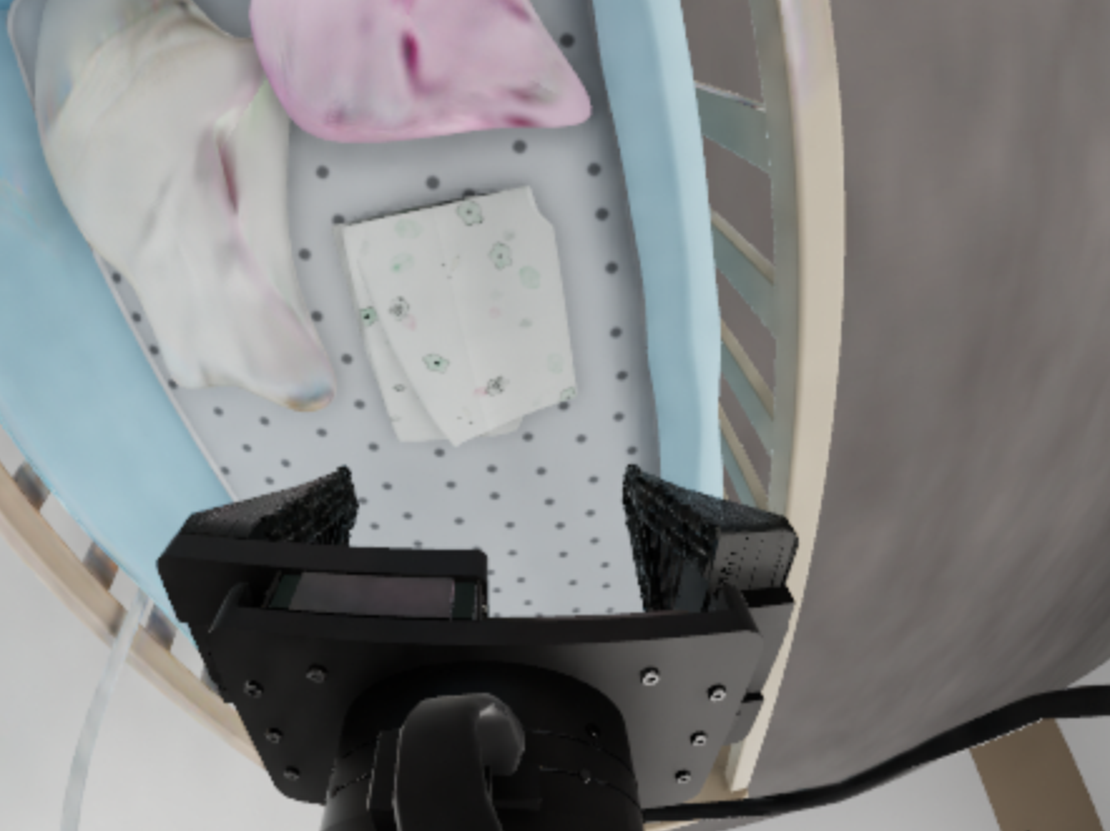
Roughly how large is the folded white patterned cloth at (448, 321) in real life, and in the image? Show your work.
True span: about 14.7 cm
Opposite edges: (364, 343), (562, 293)
Span in the image = sqrt((562 - 364)^2 + (343 - 293)^2) = 204 px
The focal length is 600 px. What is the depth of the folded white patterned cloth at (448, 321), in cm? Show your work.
Distance = focal length * true span / span in the image = 600 * 14.7 / 204 = 43.2 cm
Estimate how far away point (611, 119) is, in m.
0.352
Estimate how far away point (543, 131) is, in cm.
35.8
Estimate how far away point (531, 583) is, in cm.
60.8
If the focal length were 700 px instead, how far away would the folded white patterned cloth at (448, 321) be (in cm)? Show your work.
Distance = focal length * true span / span in the image = 700 * 14.7 / 204 = 50.4 cm
